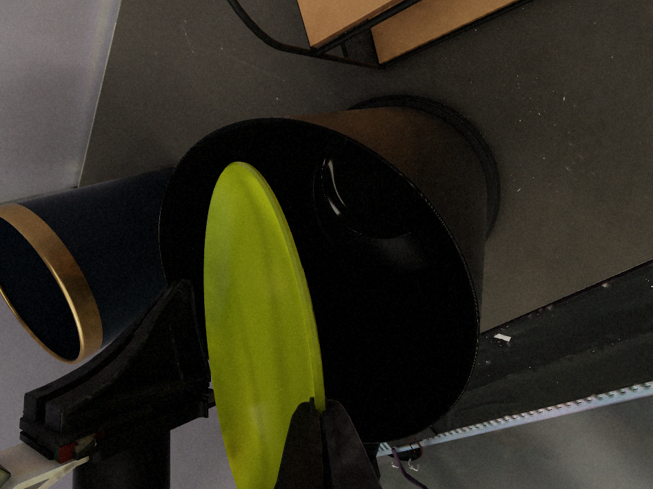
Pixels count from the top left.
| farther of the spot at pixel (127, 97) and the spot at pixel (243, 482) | the spot at pixel (127, 97) |
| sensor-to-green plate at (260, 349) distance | 145 mm |
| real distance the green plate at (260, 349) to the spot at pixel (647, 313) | 399 mm |
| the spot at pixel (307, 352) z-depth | 101 mm |
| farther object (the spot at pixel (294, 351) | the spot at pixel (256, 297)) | the spot at pixel (256, 297) |
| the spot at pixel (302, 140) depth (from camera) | 330 mm |
